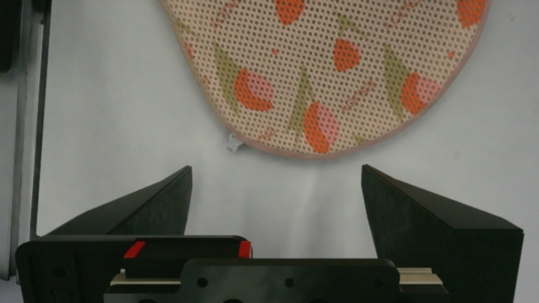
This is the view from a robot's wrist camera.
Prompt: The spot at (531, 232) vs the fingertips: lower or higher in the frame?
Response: lower

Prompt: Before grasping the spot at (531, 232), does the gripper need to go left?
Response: no

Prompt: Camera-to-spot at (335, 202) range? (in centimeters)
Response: approx. 25.7 centimeters

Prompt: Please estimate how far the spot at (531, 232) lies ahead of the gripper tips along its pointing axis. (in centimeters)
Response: approx. 6.8 centimeters

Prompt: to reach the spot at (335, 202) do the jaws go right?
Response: yes

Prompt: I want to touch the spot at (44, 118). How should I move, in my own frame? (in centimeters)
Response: left by 19.1 centimeters; up by 2.4 centimeters; forward by 10.3 centimeters

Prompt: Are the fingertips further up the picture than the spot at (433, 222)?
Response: yes

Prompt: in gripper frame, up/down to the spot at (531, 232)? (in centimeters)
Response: down by 6.1 centimeters

